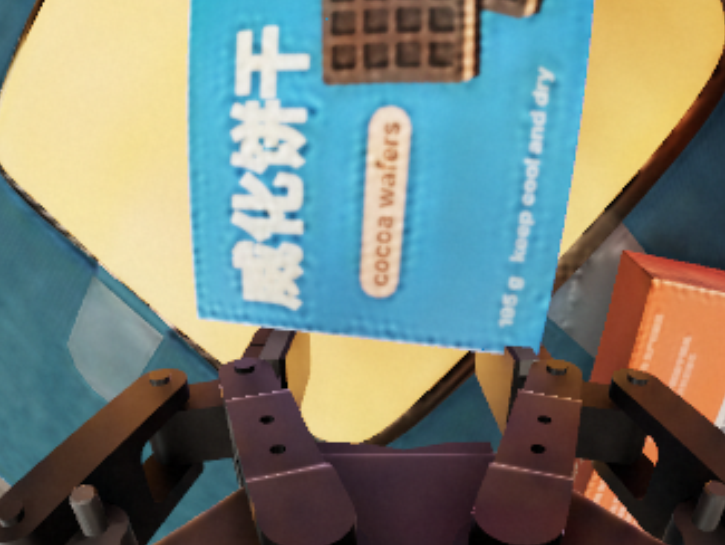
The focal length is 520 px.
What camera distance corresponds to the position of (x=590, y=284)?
0.214 m

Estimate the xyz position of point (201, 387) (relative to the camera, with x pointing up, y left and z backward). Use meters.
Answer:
(-0.026, 0.037, -0.114)

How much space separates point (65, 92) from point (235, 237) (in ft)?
0.606

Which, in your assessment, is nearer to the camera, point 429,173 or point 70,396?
point 429,173

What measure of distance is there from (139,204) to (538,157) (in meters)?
0.201

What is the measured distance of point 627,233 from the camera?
0.204 m

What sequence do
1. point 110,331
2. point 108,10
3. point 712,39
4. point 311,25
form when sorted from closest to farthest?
point 311,25 → point 712,39 → point 108,10 → point 110,331

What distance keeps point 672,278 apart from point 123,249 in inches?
9.93

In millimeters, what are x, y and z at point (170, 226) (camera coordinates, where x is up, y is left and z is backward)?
(24, 93, -244)

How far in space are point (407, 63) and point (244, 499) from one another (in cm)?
9.2

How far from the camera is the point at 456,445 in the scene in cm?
8.7

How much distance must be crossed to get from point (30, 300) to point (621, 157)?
1.084 feet

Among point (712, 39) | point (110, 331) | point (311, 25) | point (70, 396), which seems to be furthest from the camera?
point (70, 396)

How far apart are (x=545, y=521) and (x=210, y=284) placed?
105mm

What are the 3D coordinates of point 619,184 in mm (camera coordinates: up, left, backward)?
(39, -105, -197)

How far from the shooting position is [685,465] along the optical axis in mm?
78

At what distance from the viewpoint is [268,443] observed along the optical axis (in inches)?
3.03

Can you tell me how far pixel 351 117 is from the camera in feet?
0.376

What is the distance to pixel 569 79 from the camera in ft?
0.337

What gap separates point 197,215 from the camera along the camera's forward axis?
0.129m

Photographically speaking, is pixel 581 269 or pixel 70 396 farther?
pixel 70 396

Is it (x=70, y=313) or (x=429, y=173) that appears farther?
(x=70, y=313)

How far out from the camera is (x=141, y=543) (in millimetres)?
87
